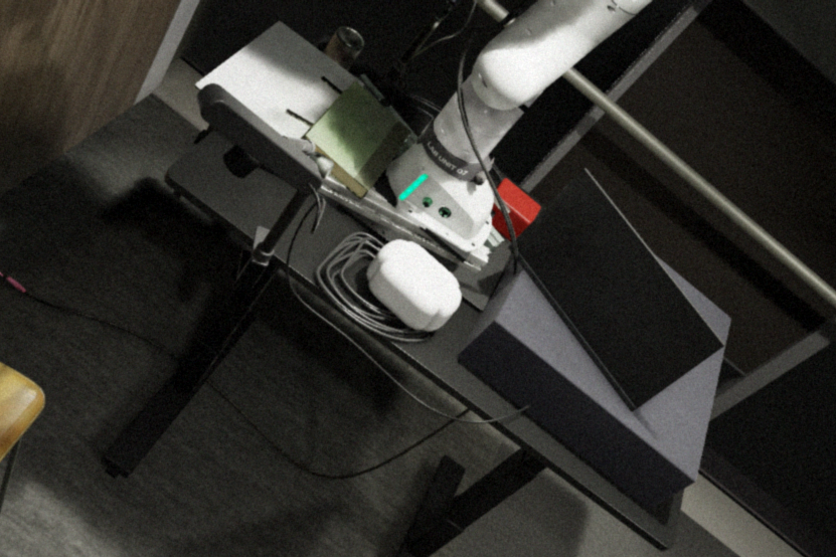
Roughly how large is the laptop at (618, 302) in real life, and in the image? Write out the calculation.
Actual size ≈ 35.4 cm
Edge pixels: (545, 208), (678, 378)
Apparent size = √((678 - 545)² + (378 - 208)²) = 216 px
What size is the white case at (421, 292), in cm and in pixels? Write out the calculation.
Actual size ≈ 15.7 cm
Edge pixels: (377, 253), (449, 317)
Apparent size = √((449 - 377)² + (317 - 253)²) = 96 px
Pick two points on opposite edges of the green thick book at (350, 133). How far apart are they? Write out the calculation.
Actual size ≈ 14.2 cm
Edge pixels: (325, 111), (386, 166)
Apparent size = √((386 - 325)² + (166 - 111)²) = 82 px
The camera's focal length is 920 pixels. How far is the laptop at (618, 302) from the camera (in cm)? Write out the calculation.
Distance = focal length × actual size / apparent size = 920 × 35.4 / 216 = 150.8 cm
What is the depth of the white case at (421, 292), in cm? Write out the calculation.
Distance = focal length × actual size / apparent size = 920 × 15.7 / 96 = 150.5 cm
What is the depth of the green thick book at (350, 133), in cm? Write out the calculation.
Distance = focal length × actual size / apparent size = 920 × 14.2 / 82 = 159.3 cm
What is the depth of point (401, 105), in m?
1.893
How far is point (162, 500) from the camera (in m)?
2.116
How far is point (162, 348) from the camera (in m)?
2.333
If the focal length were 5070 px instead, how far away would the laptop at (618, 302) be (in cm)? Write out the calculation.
Distance = focal length × actual size / apparent size = 5070 × 35.4 / 216 = 830.9 cm
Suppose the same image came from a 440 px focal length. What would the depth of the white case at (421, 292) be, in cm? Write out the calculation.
Distance = focal length × actual size / apparent size = 440 × 15.7 / 96 = 72.0 cm
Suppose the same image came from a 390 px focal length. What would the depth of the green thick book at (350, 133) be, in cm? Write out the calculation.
Distance = focal length × actual size / apparent size = 390 × 14.2 / 82 = 67.5 cm
